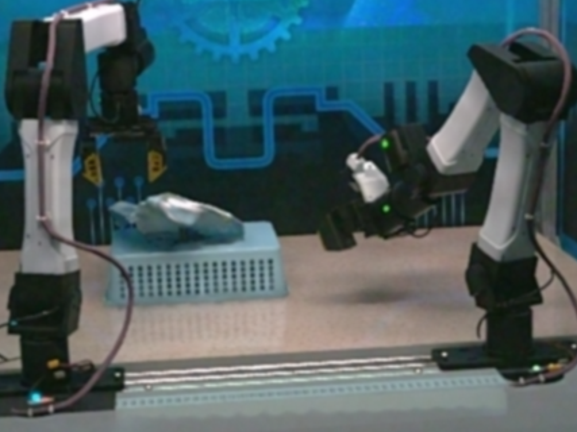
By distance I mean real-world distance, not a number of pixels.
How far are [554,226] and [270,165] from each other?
1.870ft

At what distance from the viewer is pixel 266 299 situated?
1967 millimetres

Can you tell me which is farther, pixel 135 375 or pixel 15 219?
pixel 15 219

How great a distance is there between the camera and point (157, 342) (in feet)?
5.787

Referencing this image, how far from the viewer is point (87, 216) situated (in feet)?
7.696

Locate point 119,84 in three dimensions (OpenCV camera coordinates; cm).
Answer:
(-24.6, -19.2, 178.5)

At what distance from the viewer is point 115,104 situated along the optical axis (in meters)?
1.790

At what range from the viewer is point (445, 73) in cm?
236.7

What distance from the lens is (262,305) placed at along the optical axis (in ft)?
6.332

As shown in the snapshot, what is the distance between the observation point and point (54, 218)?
5.076 ft

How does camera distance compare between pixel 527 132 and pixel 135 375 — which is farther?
pixel 135 375

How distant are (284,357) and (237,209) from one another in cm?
70.9

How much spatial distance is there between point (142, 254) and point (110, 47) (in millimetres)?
347

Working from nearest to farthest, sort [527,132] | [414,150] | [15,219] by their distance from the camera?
[527,132]
[414,150]
[15,219]

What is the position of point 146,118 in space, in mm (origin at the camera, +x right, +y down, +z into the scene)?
(-215, -149, 1860)

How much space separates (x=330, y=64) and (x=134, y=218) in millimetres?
619

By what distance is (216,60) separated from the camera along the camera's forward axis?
91.21 inches
